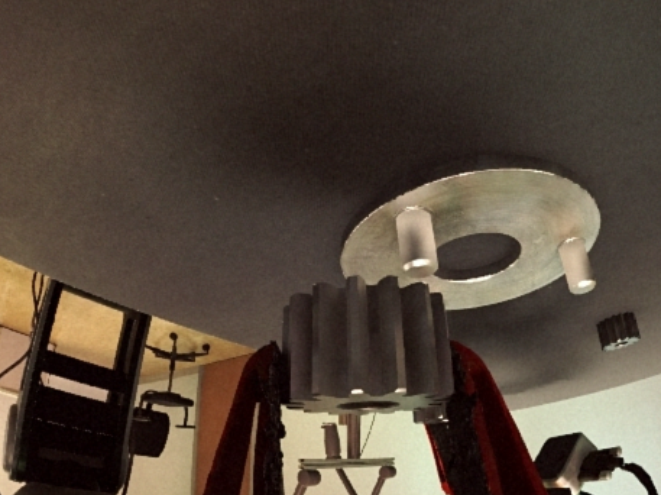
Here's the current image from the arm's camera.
What's the length of the vector from the silver carrier plate at pixel (535, 204) to the metal gear at pixel (401, 346)?
4 inches
Distance of the silver carrier plate at pixel (535, 204) from the lens?
6 inches
I'm trying to figure out if the metal gear at pixel (401, 346) or the spot at (214, 219) is closer to the camera. Which?
The metal gear at pixel (401, 346)
